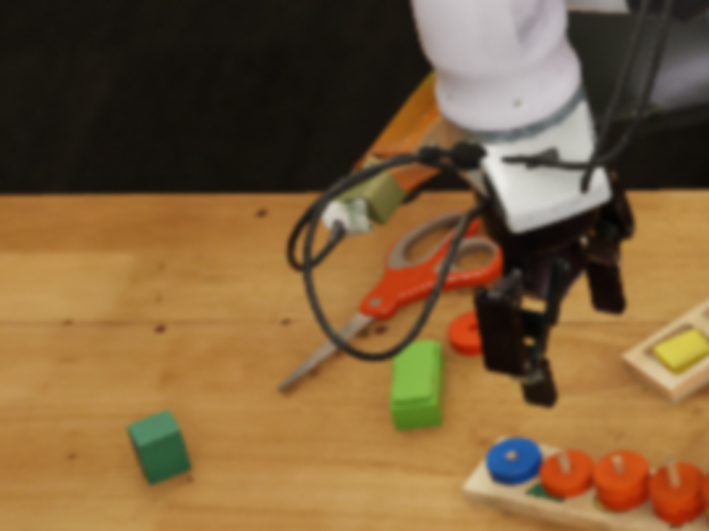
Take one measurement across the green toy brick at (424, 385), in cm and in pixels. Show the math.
Physical span ~ 3.4 cm
Edges: (393, 385), (444, 385)
Span in the image = 444 - 393 = 51 px
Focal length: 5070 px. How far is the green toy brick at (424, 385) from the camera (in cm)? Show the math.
Depth = focal length * physical span / span in the image = 5070 * 3.4 / 51 = 338.0 cm
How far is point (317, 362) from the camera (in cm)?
340.9
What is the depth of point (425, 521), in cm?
327.2
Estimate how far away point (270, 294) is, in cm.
348.7
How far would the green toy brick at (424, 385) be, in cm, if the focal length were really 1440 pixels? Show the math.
Depth = focal length * physical span / span in the image = 1440 * 3.4 / 51 = 96.0 cm
